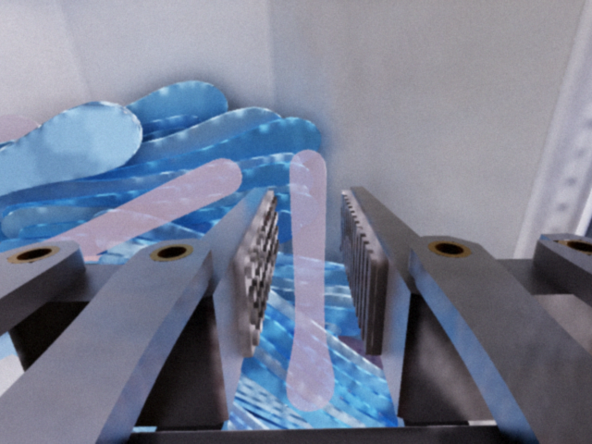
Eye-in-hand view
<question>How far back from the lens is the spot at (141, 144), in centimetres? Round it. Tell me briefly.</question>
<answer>About 12 cm.</answer>
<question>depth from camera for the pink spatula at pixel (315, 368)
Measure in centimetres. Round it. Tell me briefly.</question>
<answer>Depth: 14 cm.</answer>
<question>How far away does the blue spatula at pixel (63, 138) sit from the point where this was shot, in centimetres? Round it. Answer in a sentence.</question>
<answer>It's 11 cm away.</answer>
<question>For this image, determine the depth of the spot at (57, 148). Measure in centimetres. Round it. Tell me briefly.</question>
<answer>11 cm from the camera.</answer>
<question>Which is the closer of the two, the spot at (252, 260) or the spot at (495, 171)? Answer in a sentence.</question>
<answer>I'd say the spot at (252, 260).</answer>
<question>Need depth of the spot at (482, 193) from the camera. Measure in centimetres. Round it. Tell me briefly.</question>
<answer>12 cm or so.</answer>
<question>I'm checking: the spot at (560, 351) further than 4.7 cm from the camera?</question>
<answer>no</answer>
